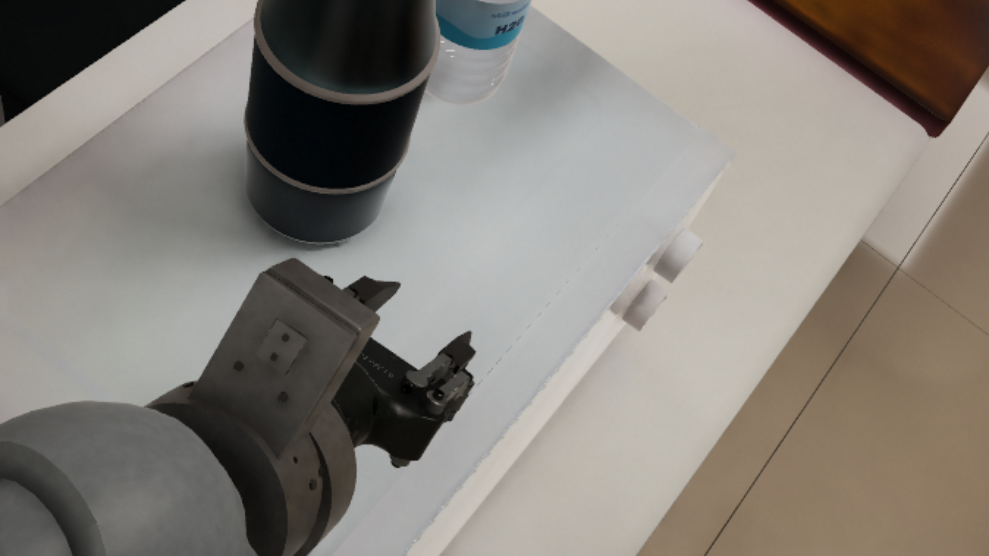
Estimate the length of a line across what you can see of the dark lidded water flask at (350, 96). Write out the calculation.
Physical size ~ 8.9 cm
Endpoints: (251, 69), (416, 115)
Size in the image = sqrt((416 - 251)**2 + (115 - 69)**2) = 171 px
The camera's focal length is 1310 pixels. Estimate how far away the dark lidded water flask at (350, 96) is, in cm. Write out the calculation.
Distance = focal length * physical size / size in the image = 1310 * 8.9 / 171 = 68.2 cm
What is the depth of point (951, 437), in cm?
204.8
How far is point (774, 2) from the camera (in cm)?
143.2
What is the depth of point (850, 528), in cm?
191.3
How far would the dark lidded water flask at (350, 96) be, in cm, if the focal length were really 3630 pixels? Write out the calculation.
Distance = focal length * physical size / size in the image = 3630 * 8.9 / 171 = 188.9 cm
